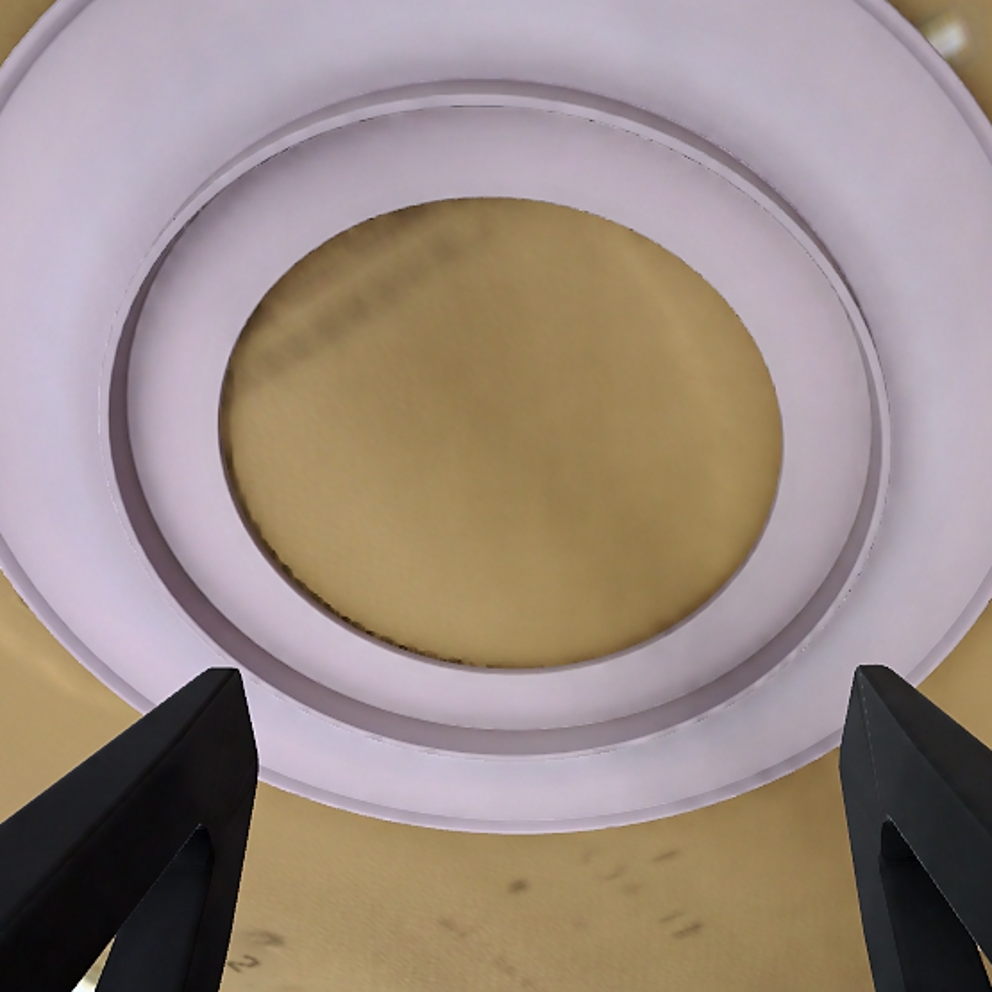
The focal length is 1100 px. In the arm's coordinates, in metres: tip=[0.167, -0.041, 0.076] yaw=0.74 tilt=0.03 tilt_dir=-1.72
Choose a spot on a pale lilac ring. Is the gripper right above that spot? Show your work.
Pale lilac ring: pixel (926, 419)
Spot straight below the gripper: (570, 318)
Error right in the picture ≈ 0.063 m
Error up in the picture ≈ -0.017 m
Picture right, in the arm's axes = (cos(yaw), sin(yaw)) = (cos(0.74), sin(0.74)) = (0.738, 0.674)
Picture up, in the arm's axes = (-sin(yaw), cos(yaw)) = (-0.674, 0.738)
Move = error right × picture right + error up × picture up = 0.063 × (0.738, 0.674) + (-0.017) × (-0.674, 0.738) = (0.058, 0.030) m
New position = tip + move = (0.167, -0.041) + (0.058, 0.030) = (0.225, -0.011) m
Distance to move = √(0.058² + 0.030²) = 0.065 m
Lined up (within 0.02 m)? 0.065 ≥ 0.02, so no
